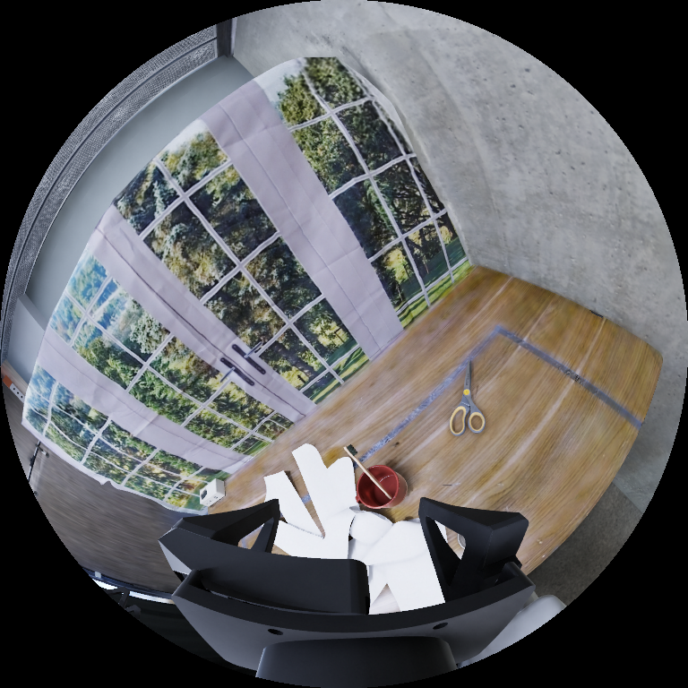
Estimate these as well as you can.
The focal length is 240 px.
Question: what sideways move puts the gripper in line with the spot at column 388, row 537?
Answer: right: 8.8 cm

Question: So how far away from us is the spot at column 388, row 537 in this picture?
Answer: 37.1 cm

Question: The spot at column 434, row 477 on the left side of the tool? Reply YES or NO.
Answer: NO

Question: Please estimate how far the spot at column 434, row 477 lies ahead of the gripper tips along its pointing axis.
Answer: 32.5 cm

Question: Tell me the up/down offset of the spot at column 388, row 537 relative to the end effector's line of sight in the wrist image.
Answer: down: 27.8 cm

